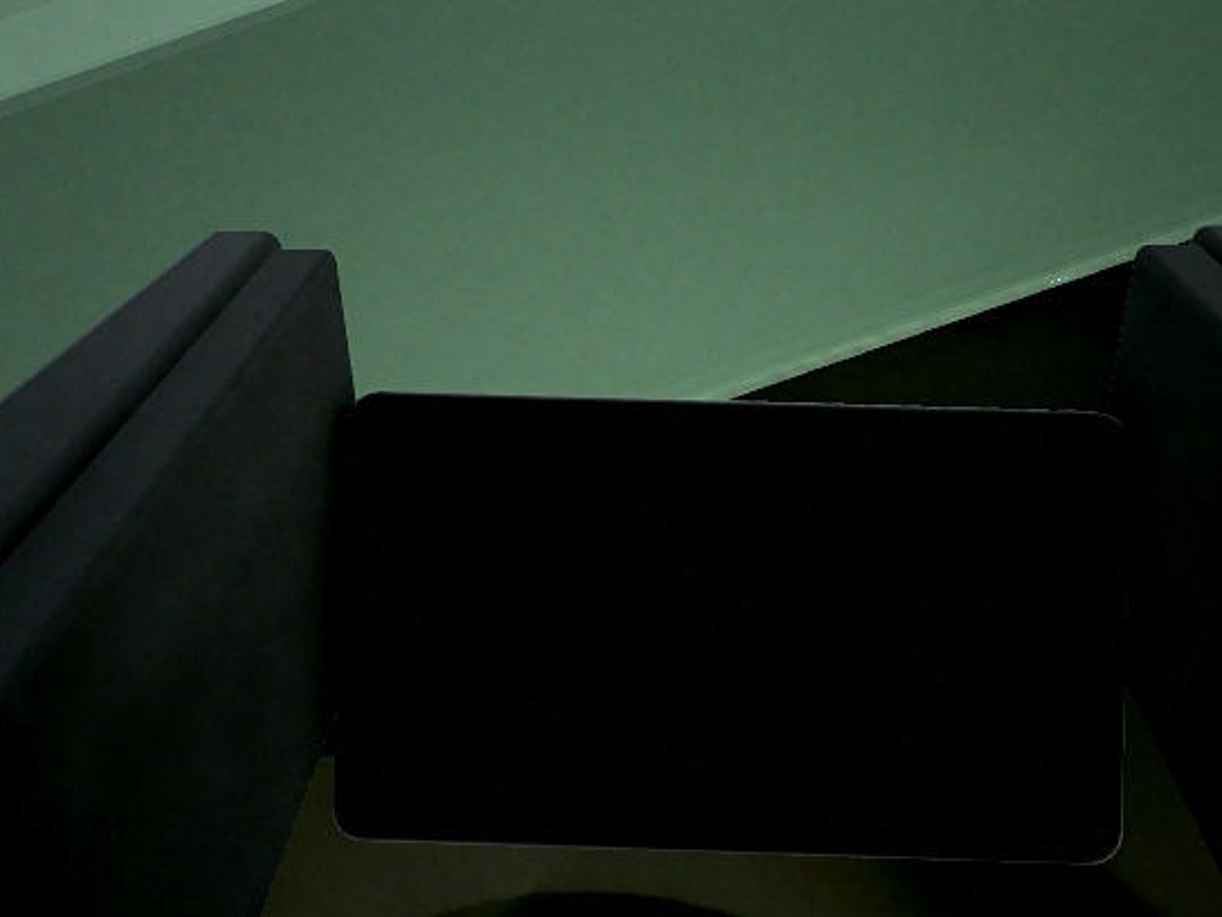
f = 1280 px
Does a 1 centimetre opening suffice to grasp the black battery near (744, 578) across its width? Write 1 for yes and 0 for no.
0

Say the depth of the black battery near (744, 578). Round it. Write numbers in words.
Seven centimetres

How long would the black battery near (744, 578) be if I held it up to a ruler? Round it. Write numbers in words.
Four centimetres

